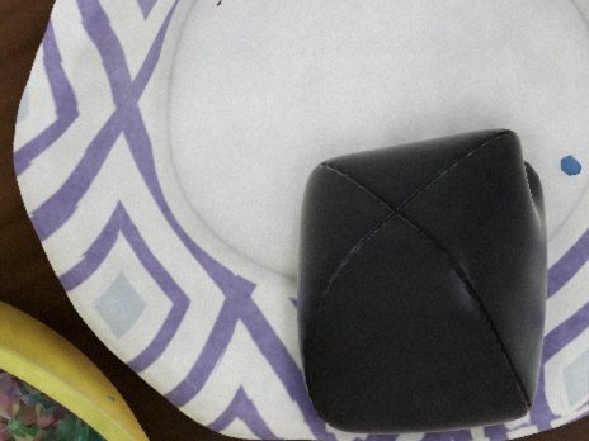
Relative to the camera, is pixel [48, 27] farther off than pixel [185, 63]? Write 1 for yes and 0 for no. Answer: 0
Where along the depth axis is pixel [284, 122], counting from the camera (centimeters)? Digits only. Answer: 30.7
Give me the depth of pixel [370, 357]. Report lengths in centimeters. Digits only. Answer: 27.4
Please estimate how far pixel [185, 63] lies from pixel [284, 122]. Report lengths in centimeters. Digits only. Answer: 2.5
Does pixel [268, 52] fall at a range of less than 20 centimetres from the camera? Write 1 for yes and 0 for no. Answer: 0
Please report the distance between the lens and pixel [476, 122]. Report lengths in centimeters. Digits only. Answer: 30.4
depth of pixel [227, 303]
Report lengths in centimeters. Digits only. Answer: 31.1
